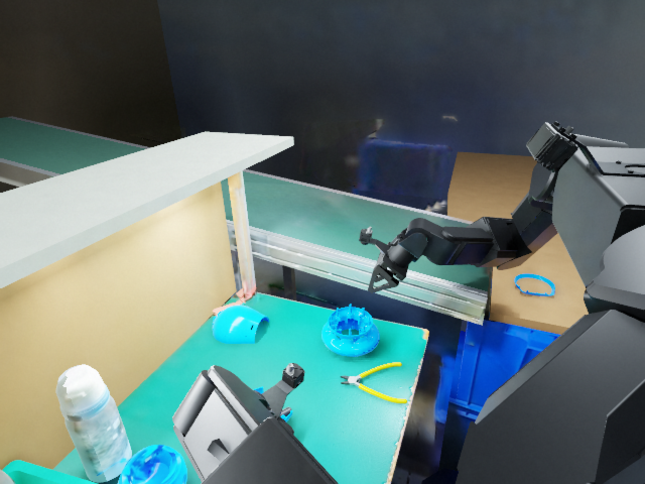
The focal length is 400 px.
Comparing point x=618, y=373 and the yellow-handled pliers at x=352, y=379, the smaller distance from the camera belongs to point x=618, y=373.
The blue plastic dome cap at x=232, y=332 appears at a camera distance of 102.2 cm.
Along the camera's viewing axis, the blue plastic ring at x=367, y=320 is 101.3 cm out.
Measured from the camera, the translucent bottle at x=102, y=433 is 65.4 cm away.
